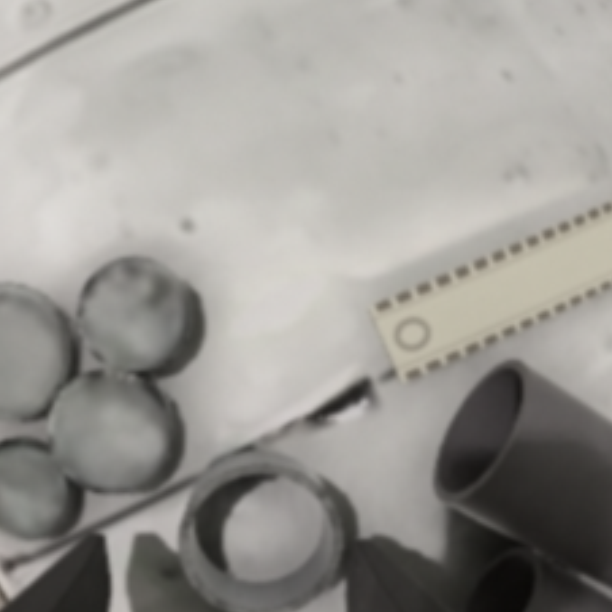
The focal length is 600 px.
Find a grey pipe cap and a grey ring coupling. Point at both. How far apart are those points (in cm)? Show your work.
Grey pipe cap: at (120, 445), depth ≈ 11.0 cm
Grey ring coupling: at (266, 605), depth ≈ 10.4 cm
Offset across the image ≈ 4.0 cm
Depth offset = 11.0 − 10.4 = 0.6 cm
Distance = √(offset across the image² + depth offset²) = √(4.0² + 0.6²) = 4.0 cm
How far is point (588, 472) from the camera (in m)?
0.088
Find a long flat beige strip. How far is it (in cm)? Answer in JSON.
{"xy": [588, 242], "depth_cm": 11.5}
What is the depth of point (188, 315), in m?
0.110
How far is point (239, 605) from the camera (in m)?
0.102
